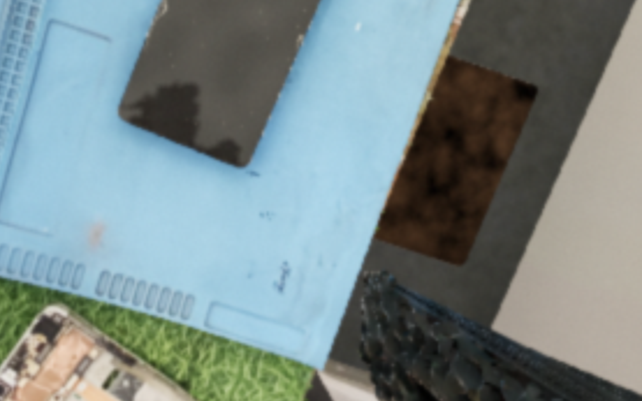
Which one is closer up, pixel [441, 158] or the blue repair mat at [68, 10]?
The closer one is the blue repair mat at [68, 10].

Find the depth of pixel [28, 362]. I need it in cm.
It's 21.5 cm away.

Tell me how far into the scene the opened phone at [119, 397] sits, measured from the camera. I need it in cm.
Close to 23.7 cm.

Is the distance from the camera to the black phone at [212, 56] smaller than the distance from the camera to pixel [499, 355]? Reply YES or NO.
NO

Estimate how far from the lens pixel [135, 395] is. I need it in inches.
It's 9.4 in away.

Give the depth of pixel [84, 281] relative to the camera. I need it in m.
Estimated at 0.214 m.

